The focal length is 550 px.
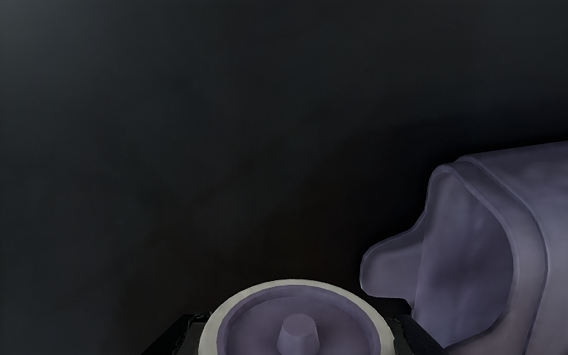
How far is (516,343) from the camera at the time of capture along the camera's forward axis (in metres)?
0.118

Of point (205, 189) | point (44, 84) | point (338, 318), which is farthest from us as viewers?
point (205, 189)

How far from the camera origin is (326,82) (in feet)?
0.403

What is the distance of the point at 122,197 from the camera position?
125mm

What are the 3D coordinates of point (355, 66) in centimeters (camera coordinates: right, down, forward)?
(1.6, -2.5, 12.3)

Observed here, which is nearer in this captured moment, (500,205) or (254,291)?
(254,291)

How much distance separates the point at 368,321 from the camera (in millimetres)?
85

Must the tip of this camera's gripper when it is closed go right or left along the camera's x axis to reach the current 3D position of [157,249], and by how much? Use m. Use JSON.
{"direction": "left", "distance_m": 0.033}

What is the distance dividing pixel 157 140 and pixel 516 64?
8.7 cm

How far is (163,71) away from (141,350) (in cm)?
7.9

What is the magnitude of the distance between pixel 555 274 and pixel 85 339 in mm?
113

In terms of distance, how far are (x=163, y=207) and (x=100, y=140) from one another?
0.072 ft

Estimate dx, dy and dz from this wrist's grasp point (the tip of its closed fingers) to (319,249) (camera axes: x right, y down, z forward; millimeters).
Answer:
(7, -10, 49)

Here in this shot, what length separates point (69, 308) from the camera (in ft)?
0.447

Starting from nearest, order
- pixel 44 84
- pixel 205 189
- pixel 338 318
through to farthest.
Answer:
pixel 338 318, pixel 44 84, pixel 205 189

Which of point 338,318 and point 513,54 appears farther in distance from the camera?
point 513,54

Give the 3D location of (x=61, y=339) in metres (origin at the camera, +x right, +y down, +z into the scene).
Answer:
(-0.057, 0.042, 0.140)

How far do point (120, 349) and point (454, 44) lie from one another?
0.115 metres

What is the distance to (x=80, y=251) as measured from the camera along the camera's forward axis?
0.129m

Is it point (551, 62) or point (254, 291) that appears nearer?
point (254, 291)

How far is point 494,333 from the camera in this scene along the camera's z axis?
0.115 meters

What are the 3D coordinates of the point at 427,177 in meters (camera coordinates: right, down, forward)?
(0.037, 0.000, 0.143)

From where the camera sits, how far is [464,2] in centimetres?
12.1

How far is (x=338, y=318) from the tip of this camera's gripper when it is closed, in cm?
1.3

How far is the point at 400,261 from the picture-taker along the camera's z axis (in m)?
0.150
